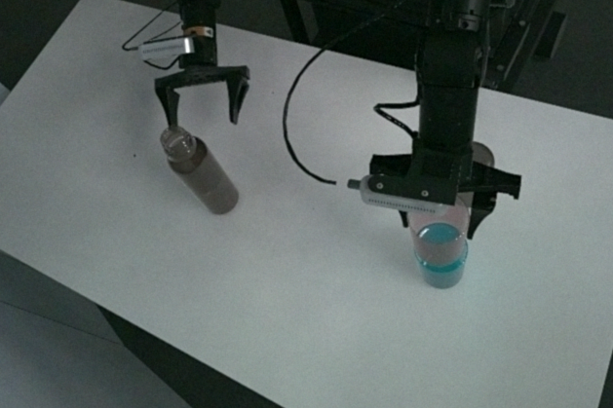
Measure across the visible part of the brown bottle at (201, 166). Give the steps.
Actual size: about 6.4 cm
Endpoints: (183, 183), (214, 155)
Size in pixels = sqrt((214 - 183)^2 + (183 - 155)^2) = 42 px
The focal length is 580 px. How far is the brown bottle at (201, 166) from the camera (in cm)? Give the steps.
Depth = focal length * actual size / size in pixels = 580 * 6.4 / 42 = 88.4 cm
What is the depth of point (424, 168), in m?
0.593
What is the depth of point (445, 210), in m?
0.585
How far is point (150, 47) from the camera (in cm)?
91.4
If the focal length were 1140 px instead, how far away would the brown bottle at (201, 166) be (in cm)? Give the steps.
Depth = focal length * actual size / size in pixels = 1140 * 6.4 / 42 = 173.7 cm
